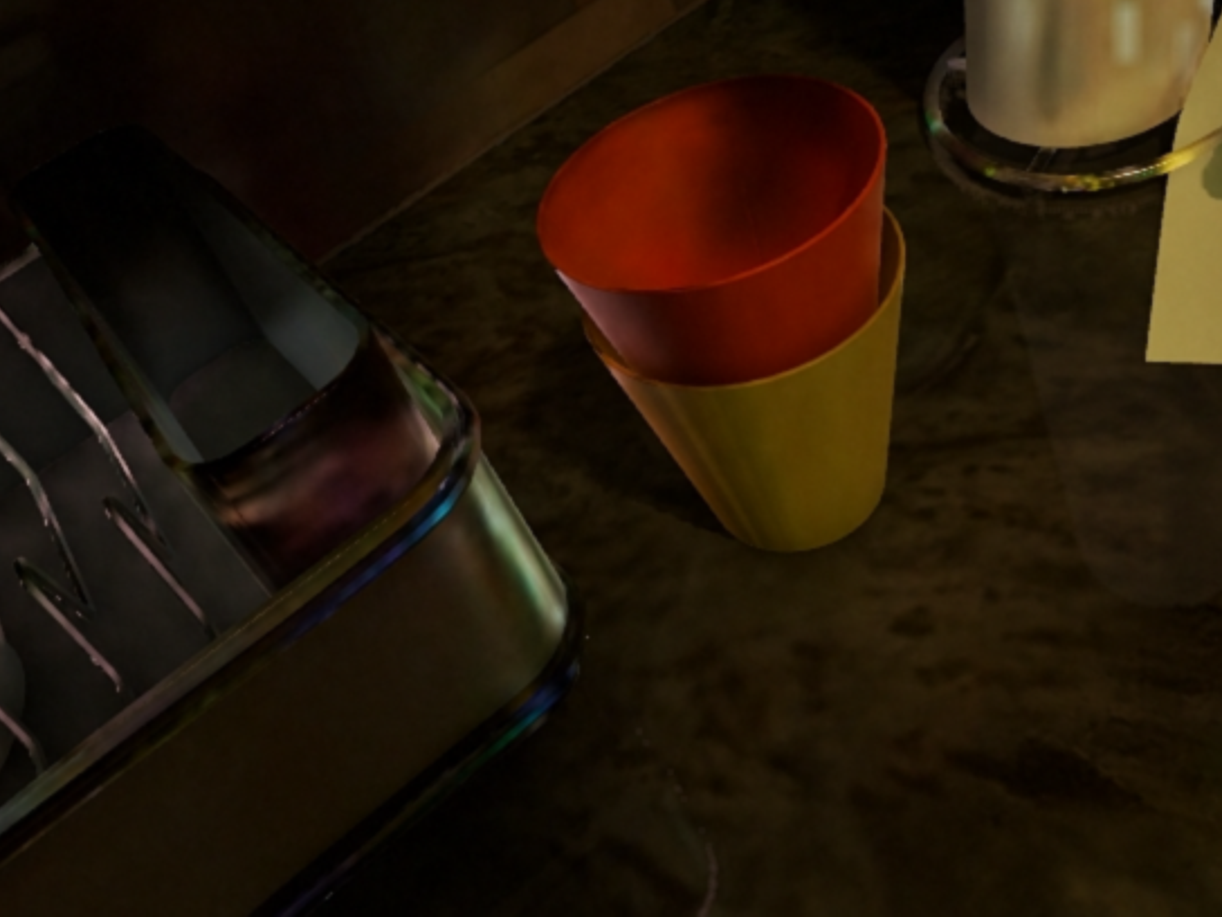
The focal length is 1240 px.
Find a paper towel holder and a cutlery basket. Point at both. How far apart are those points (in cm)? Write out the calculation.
Paper towel holder: at (946, 140), depth ≈ 46.0 cm
Cutlery basket: at (135, 205), depth ≈ 41.2 cm
Difference across the image ≈ 28.6 cm
Depth difference = 46.0 - 41.2 = 4.8 cm
Distance = √(difference across the image² + depth difference²) = √(28.6² + 4.8²) = 29.0 cm
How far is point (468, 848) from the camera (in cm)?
33.5
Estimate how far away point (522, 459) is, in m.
0.43
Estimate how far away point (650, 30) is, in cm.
60.5
